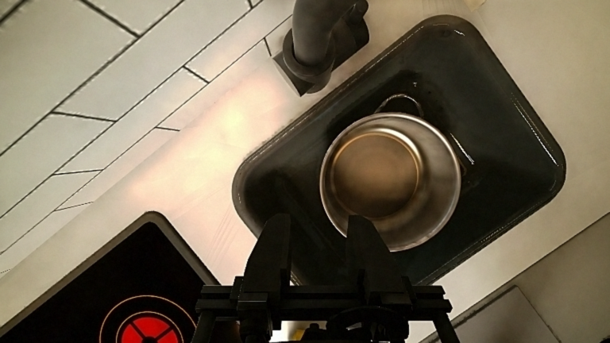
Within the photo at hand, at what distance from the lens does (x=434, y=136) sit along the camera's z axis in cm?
22.7

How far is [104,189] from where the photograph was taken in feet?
0.72

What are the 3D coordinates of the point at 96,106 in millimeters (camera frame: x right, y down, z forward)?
(-100, -31, 126)

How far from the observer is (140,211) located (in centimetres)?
22.6

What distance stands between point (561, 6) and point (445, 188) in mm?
164

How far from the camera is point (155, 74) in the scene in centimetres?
13.4

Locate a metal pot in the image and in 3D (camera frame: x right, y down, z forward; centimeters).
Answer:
(372, 160), at (7.1, -1.1, 27.6)

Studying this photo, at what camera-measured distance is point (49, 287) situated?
0.23 m

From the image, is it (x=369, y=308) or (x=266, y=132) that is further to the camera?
(x=266, y=132)

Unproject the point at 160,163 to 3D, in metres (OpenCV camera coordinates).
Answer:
(-0.123, -0.006, 0.222)

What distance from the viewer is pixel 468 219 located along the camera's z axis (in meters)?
0.24

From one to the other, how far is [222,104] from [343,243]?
0.612 ft

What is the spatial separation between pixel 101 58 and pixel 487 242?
27.6cm

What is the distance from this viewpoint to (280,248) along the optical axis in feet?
0.38

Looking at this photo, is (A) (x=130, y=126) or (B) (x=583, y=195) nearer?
(A) (x=130, y=126)

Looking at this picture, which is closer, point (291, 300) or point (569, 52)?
point (291, 300)

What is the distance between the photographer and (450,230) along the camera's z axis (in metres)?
0.25

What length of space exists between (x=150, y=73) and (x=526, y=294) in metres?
0.48
